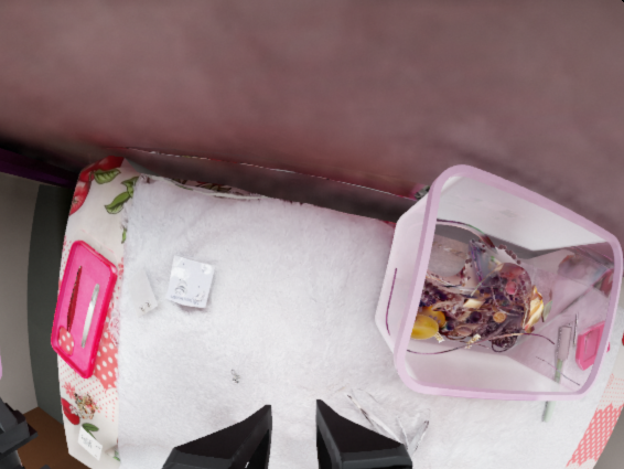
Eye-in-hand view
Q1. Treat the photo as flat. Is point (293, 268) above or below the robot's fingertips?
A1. above

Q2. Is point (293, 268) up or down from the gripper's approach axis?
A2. up

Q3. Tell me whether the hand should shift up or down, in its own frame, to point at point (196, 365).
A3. down

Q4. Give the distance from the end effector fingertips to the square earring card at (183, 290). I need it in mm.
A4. 147

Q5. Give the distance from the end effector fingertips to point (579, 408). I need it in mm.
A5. 393

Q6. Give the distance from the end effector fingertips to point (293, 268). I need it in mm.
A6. 125

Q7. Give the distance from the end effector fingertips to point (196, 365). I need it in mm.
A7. 146

